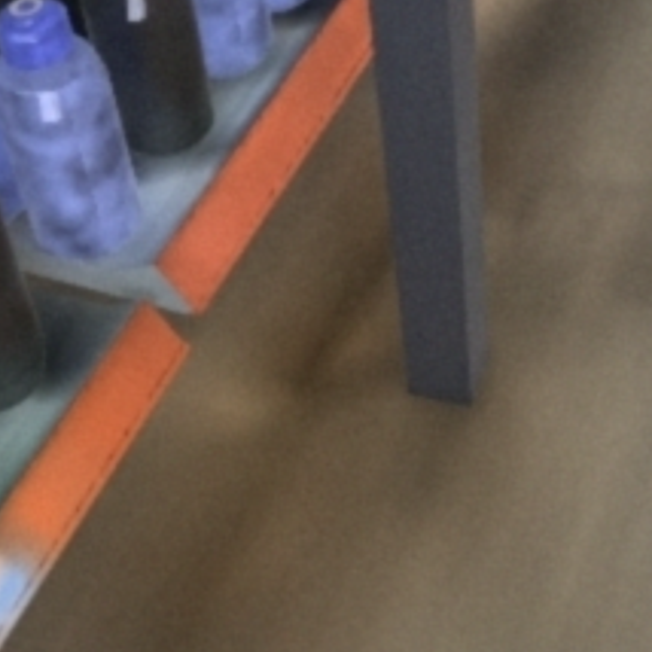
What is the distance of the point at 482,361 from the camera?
0.94 metres

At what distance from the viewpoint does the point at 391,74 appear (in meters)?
0.75

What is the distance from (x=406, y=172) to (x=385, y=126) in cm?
3.3

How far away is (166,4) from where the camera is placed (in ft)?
2.72

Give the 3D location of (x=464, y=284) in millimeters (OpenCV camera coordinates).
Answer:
(80, -25, 855)

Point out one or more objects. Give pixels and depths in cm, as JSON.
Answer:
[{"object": "bottle", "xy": [44, 138], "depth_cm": 77.8}]

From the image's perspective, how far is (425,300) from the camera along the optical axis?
0.88 m

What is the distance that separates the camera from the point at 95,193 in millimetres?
815

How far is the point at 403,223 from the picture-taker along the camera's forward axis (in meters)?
0.83

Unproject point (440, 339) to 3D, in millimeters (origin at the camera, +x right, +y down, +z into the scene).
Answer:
(69, 8, 899)

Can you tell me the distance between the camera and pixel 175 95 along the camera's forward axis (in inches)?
34.31

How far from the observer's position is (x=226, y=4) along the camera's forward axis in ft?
2.99

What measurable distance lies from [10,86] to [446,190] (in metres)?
0.24
